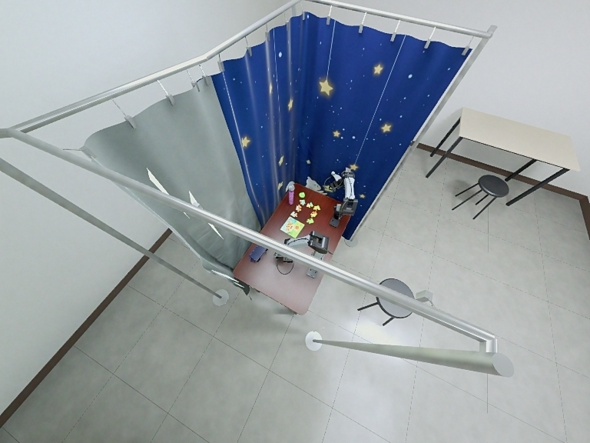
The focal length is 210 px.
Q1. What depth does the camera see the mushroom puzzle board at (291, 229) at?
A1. approximately 5.5 ft

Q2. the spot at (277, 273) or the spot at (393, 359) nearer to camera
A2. the spot at (277, 273)

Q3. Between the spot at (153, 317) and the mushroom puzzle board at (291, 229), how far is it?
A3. approximately 5.4 ft

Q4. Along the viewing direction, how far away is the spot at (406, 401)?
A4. approximately 5.8 ft

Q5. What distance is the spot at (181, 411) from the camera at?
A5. approximately 5.5 ft

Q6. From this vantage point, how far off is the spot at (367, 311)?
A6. approximately 6.9 ft

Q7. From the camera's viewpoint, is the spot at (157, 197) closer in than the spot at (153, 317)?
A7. yep

